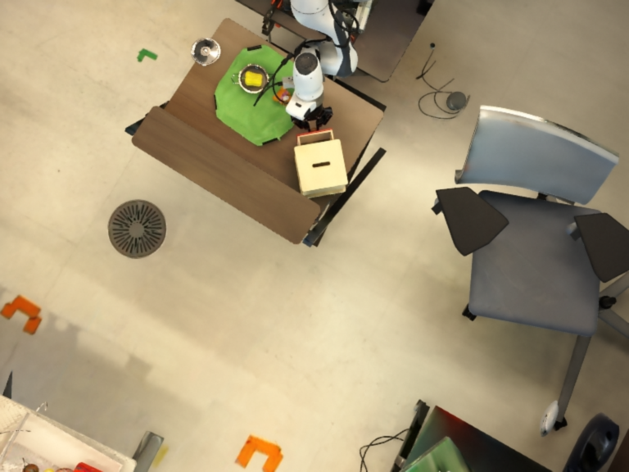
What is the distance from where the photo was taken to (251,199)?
3.078 meters

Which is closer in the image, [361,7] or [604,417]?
[361,7]

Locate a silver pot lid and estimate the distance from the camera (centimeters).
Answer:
[206, 56], 327.1 centimeters

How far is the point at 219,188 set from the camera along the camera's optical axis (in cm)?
308.2

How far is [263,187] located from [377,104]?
100.8 centimetres

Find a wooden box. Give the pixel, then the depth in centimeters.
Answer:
(313, 151), 311.7 centimeters

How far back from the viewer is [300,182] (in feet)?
10.521

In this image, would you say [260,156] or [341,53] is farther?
[260,156]

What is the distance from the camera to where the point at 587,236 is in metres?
3.204

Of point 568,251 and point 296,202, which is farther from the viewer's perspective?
point 568,251

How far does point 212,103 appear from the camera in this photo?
10.669ft

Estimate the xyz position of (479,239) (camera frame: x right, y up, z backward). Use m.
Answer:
(0.539, -0.012, -3.203)

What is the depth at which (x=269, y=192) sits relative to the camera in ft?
10.107

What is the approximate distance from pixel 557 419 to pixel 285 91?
63.74 inches

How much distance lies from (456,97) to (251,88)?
1041 millimetres

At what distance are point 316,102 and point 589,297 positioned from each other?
3.880 feet

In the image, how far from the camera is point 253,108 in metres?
3.248

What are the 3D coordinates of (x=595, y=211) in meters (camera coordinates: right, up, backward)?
(0.972, 0.084, -3.400)

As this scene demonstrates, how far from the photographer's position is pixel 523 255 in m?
3.380
